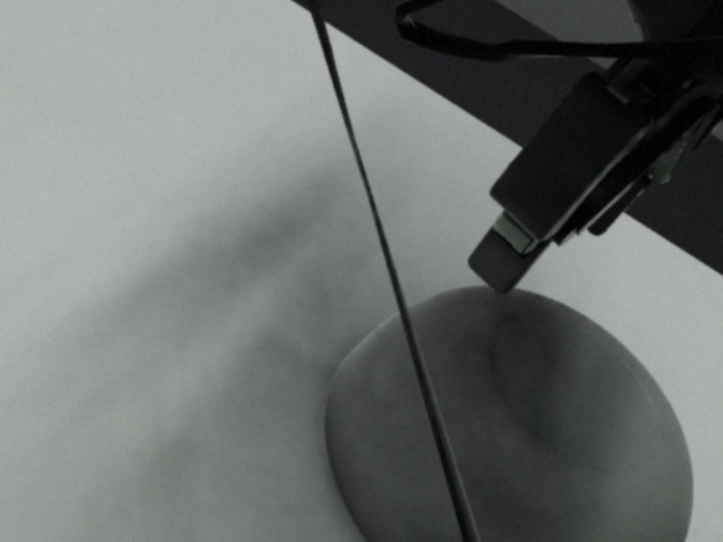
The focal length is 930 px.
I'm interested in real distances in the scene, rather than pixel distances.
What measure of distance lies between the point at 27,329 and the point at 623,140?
24.4 centimetres

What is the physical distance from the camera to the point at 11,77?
482 mm

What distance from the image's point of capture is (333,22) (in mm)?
2283

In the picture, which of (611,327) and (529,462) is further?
(611,327)

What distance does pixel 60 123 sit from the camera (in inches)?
18.70

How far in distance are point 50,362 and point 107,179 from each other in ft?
0.401

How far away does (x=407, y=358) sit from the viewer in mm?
394

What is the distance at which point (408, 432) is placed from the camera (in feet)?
1.232

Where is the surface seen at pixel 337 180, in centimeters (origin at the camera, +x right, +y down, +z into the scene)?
(-1.5, -5.3, 54.8)

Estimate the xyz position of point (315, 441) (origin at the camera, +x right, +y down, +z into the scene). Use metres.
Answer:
(-0.021, 0.075, 0.410)

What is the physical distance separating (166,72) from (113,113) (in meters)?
0.060

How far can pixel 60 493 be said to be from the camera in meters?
0.339

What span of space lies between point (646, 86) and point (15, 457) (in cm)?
27.0

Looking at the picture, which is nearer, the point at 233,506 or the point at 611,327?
the point at 233,506

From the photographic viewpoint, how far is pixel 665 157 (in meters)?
0.419

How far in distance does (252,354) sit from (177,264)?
5.9 centimetres

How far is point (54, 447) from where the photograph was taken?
13.78 inches

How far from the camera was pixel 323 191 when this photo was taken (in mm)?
535

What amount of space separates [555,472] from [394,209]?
0.225 meters

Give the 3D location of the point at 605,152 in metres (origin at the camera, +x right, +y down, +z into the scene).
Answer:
(0.082, -0.040, 0.327)
